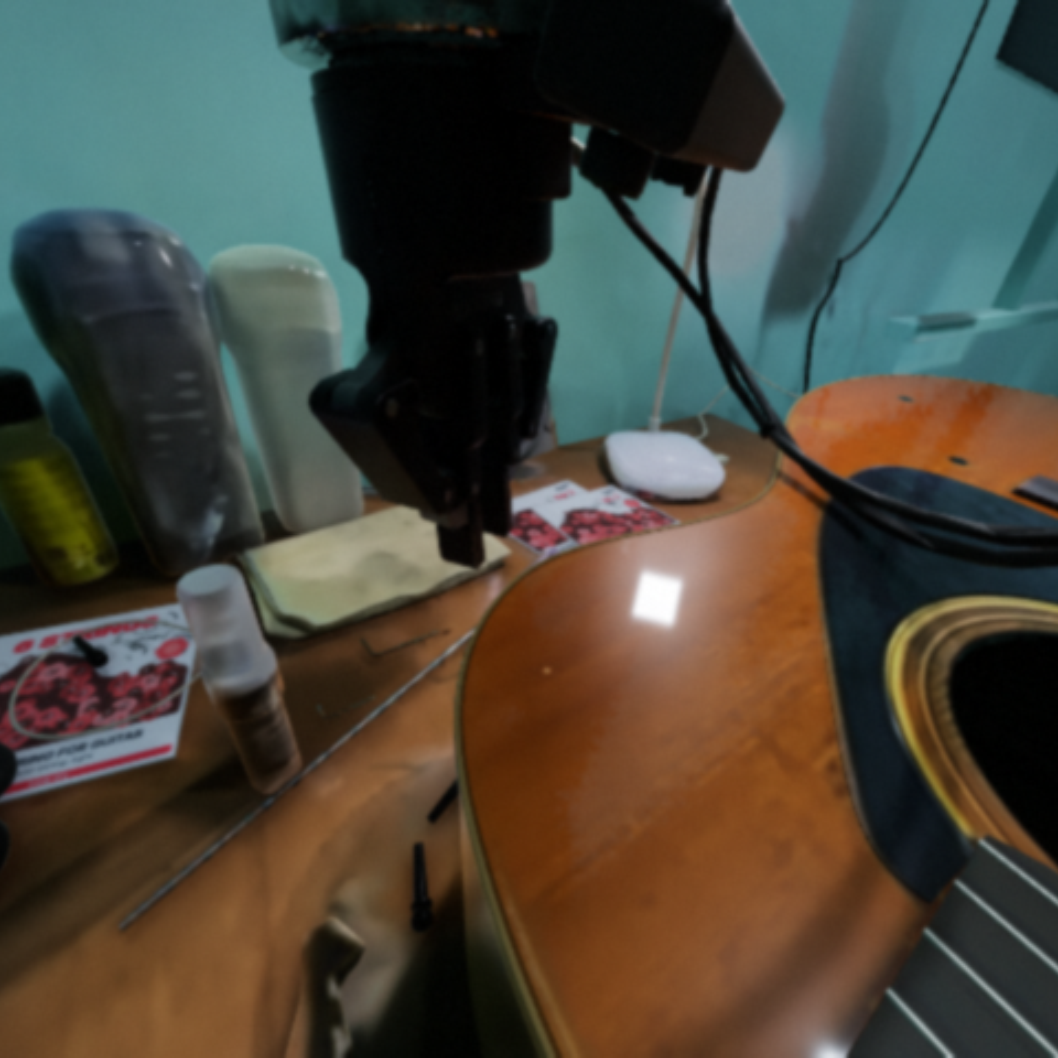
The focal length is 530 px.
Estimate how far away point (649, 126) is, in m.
0.10
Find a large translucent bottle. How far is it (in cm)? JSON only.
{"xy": [188, 470], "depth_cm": 29.1}
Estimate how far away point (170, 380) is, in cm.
26.6
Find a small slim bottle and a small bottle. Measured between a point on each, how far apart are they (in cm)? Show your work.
Small slim bottle: at (252, 695), depth ~ 18.2 cm
Small bottle: at (58, 497), depth ~ 28.1 cm
Offset in the image plane ~ 17.7 cm
Depth offset = 28.1 - 18.2 = 9.9 cm
Distance = sqrt(offset in the image plane**2 + depth offset**2) = sqrt(17.7**2 + 9.9**2) = 20.3 cm
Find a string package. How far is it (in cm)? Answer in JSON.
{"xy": [31, 682], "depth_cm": 24.6}
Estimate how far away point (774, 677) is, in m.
0.14
